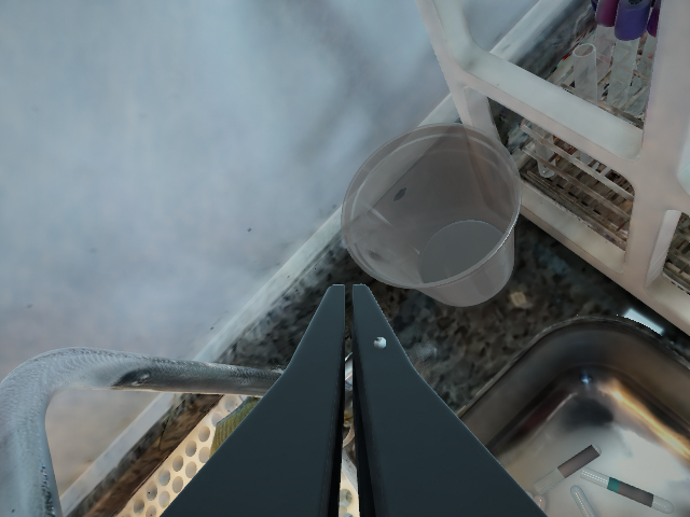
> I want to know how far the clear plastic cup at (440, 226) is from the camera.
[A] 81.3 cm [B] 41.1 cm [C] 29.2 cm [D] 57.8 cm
B
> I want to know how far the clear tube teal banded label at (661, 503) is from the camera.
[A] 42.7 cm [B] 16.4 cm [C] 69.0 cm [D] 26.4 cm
A
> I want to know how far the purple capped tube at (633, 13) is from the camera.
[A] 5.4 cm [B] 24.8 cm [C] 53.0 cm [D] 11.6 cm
B
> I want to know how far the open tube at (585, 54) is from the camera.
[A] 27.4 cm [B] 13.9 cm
A
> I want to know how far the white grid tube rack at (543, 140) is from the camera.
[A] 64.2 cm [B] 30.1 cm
B
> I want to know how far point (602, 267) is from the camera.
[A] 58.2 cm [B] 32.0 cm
B
